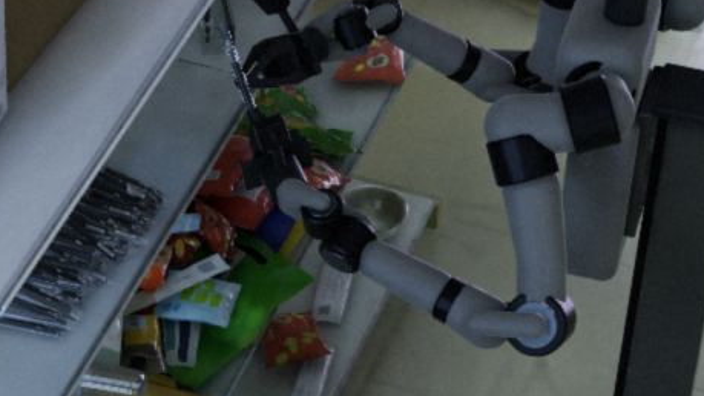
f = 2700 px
- Distance to the point at <192, 386> exceeds distance to the point at <560, 97> by how much? Answer in a sentence.
- The point at <192, 386> is more remote from the camera than the point at <560, 97> by 67cm.
- Under 720cm from the camera, the point at <614, 37>? (yes/no)
- yes
- From where this photo was taken, how far away is the point at <531, 186>? Answer in a sentence.
- Measured from the camera, the point at <531, 186> is 356cm away.
- Please tell me the depth of the point at <16, 45> as seen from the camera. Answer in a sentence.
- Seen from the camera, the point at <16, 45> lies at a depth of 342cm.
- How far into the scene is the point at <683, 246>, counting from the camera? Answer in a sentence.
- The z-distance from the camera to the point at <683, 246> is 381cm.
